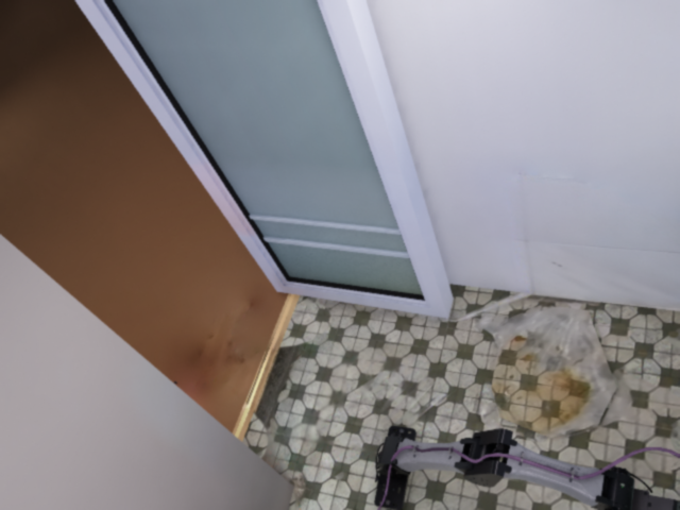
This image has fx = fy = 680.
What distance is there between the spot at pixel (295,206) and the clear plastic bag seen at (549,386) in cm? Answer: 77 centimeters.
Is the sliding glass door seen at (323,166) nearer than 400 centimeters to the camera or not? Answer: Yes.
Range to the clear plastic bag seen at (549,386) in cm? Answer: 170 centimeters.
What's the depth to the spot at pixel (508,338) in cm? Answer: 180 centimeters.
